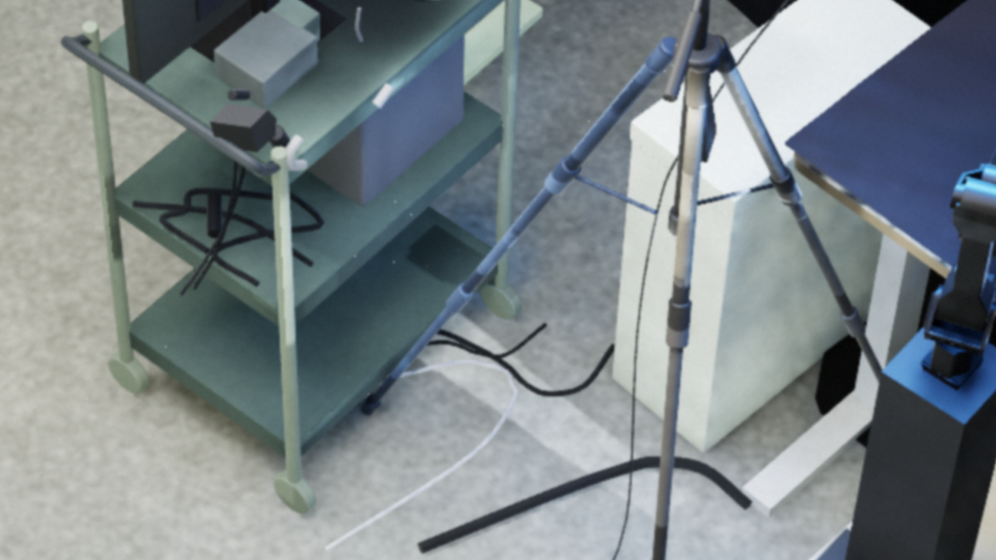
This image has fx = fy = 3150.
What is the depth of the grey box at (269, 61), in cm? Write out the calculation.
Actual span ≈ 11.6 cm
Endpoints: (241, 27), (291, 87)
Apparent span = √((291 − 241)² + (87 − 27)²) = 78 px
Distance from the camera = focal length × actual span / apparent span = 3150 × 11.6 / 78 = 468.5 cm
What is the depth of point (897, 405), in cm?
440.9
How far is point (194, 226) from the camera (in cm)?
495.6
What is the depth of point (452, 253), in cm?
538.6
